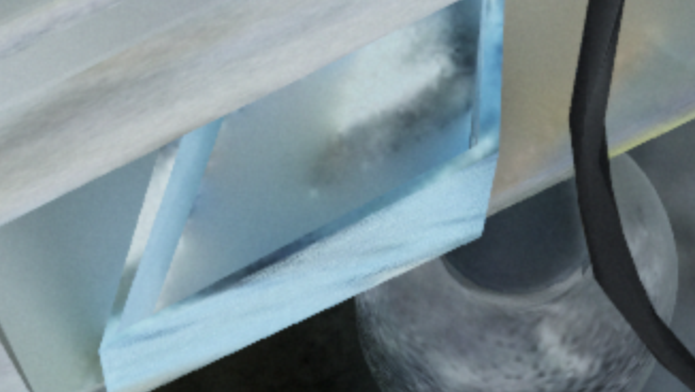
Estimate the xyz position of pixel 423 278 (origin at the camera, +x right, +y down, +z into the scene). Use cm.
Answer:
(1.4, 1.6, 90.4)

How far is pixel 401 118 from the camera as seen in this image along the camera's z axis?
2.549 feet

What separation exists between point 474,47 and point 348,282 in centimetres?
4.9

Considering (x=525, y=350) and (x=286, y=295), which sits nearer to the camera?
(x=286, y=295)

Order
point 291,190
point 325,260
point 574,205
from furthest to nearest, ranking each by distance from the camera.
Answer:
point 574,205
point 291,190
point 325,260

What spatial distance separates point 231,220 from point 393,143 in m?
0.029

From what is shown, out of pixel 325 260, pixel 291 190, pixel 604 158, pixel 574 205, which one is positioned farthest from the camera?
pixel 574 205

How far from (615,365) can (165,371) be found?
0.178m

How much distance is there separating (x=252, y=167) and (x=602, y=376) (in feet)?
0.523

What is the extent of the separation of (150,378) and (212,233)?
30 millimetres

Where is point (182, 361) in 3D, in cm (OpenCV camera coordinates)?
(-2.6, 2.6, 75.5)

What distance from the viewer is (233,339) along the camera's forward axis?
75.9 centimetres

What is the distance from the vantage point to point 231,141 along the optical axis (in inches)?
30.57

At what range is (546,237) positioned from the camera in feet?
2.872

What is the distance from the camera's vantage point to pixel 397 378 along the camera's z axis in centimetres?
93.1

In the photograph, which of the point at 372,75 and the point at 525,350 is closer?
the point at 372,75

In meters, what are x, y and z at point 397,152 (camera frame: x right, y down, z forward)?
(0.008, -0.007, 0.776)

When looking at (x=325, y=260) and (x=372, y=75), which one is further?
(x=372, y=75)

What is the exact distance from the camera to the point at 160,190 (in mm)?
699

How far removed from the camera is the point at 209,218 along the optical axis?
2.540ft

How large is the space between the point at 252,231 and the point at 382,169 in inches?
0.93

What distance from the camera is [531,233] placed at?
0.876 meters

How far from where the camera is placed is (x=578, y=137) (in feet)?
2.111
